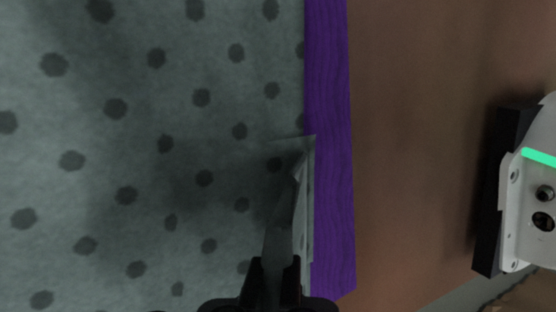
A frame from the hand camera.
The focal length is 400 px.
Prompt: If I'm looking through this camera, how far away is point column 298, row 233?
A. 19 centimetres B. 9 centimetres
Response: A

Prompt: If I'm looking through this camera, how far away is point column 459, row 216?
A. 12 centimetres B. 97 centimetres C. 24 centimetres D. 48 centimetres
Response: D

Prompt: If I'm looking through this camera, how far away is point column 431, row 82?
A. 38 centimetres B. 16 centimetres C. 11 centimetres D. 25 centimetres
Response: A

